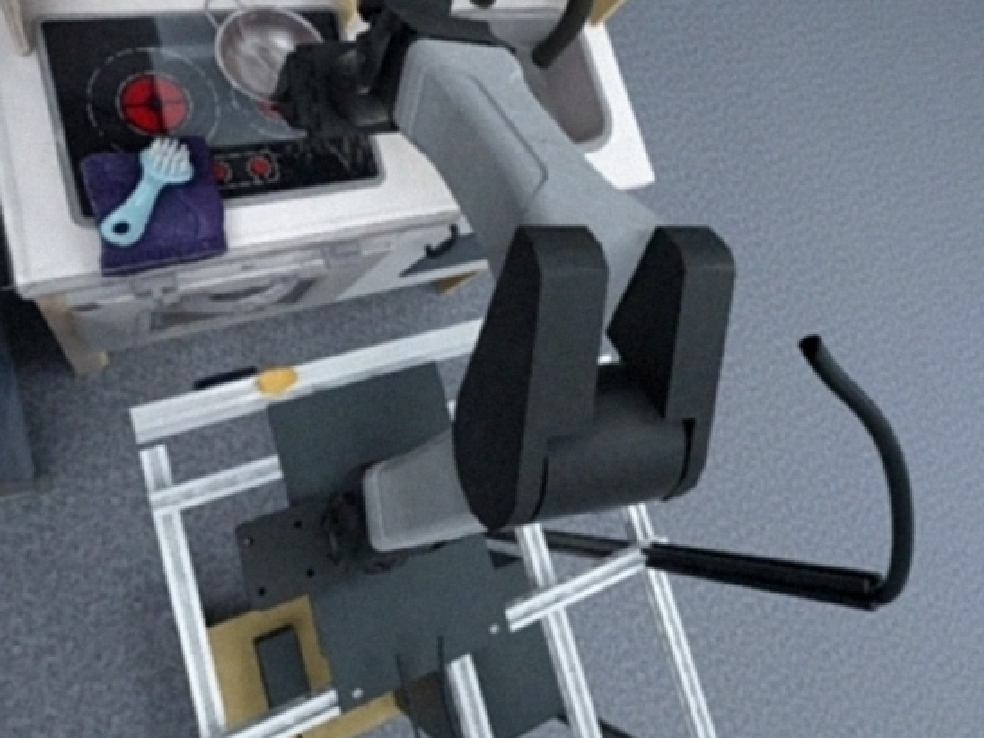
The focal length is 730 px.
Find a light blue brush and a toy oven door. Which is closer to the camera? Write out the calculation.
Light blue brush: at (157, 173), depth ≈ 60.7 cm
Toy oven door: at (189, 316), depth ≈ 91.5 cm
Depths: 60.7 < 91.5
Closer: light blue brush
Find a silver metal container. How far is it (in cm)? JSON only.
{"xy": [248, 45], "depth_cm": 68.0}
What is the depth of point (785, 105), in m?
1.960
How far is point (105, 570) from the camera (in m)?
1.103
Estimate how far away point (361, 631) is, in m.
0.615
